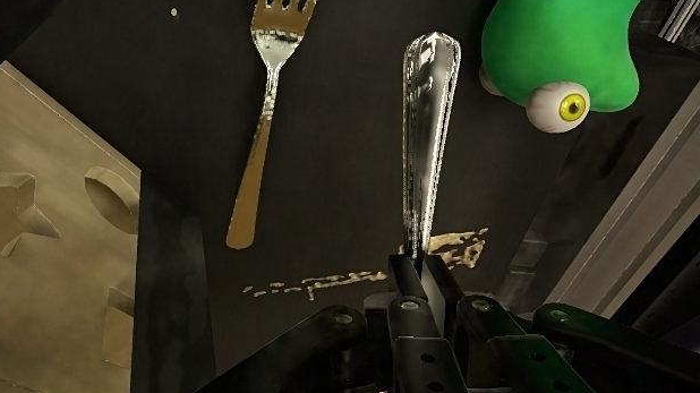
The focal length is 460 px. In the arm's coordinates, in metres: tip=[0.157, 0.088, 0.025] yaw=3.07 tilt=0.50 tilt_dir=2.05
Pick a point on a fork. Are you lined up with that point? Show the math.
Fork: pixel (280, 40)
Spot straight below the gripper: (328, 131)
Offset right in the image ≈ -0.023 m
Offset up in the image ≈ 0.054 m
Image right, in the arm's axes = (cos(yaw), sin(yaw)) = (cos(3.07), sin(3.07)) = (-0.997, 0.072)
Image up, in the arm's axes = (-sin(yaw), cos(yaw)) = (-0.072, -0.997)
Move = offset right × image right + offset up × image up = -0.023 × (-0.997, 0.072) + 0.054 × (-0.072, -0.997) = (0.019, -0.055) m
Target = tip + move = (0.157, 0.088) + (0.019, -0.055) = (0.176, 0.033) m
Distance to move = √(0.019² + (-0.055)²) = 0.058 m
Lined up (within 0.02 m)? 0.058 ≥ 0.02, so no
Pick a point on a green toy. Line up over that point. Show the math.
Green toy: pixel (552, 28)
Spot straight below the gripper: (328, 131)
Offset right in the image ≈ 0.081 m
Offset up in the image ≈ 0.065 m
Image right, in the arm's axes = (cos(yaw), sin(yaw)) = (cos(3.07), sin(3.07)) = (-0.997, 0.072)
Image up, in the arm's axes = (-sin(yaw), cos(yaw)) = (-0.072, -0.997)
Move = offset right × image right + offset up × image up = 0.081 × (-0.997, 0.072) + 0.065 × (-0.072, -0.997) = (-0.085, -0.059) m
Target = tip + move = (0.157, 0.088) + (-0.085, -0.059) = (0.072, 0.029) m
Distance to move = √((-0.085)² + (-0.059)²) = 0.103 m
Lined up before the move (within 0.02 m)? 0.103 ≥ 0.02, so no
